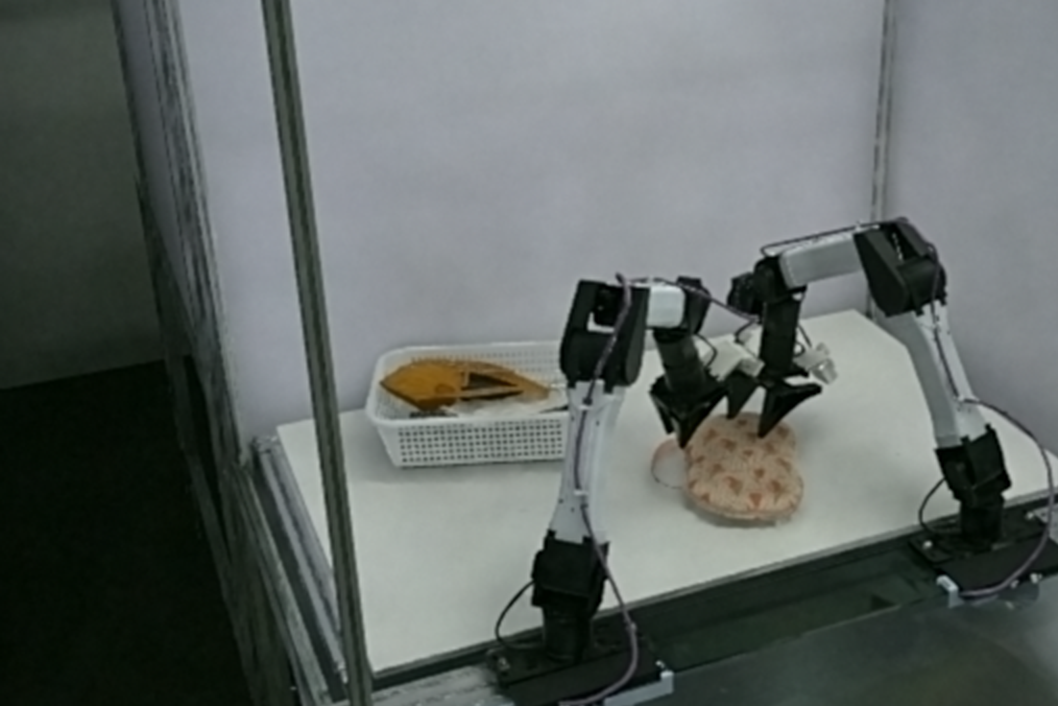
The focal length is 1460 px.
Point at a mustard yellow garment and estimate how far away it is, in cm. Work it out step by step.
Position in the image: (420, 377)
Endpoints: (384, 390), (519, 374)
Size in pixels = √((519 − 384)² + (390 − 374)²) = 136 px
Physical size ≈ 22.7 cm
Depth = focal length × physical size / size in pixels = 1460 × 22.7 / 136 = 243.7 cm
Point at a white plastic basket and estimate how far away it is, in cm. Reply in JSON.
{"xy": [389, 429], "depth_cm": 222.0}
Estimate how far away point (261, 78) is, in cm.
221.1
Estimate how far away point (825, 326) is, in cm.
273.9
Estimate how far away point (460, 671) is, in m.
1.824
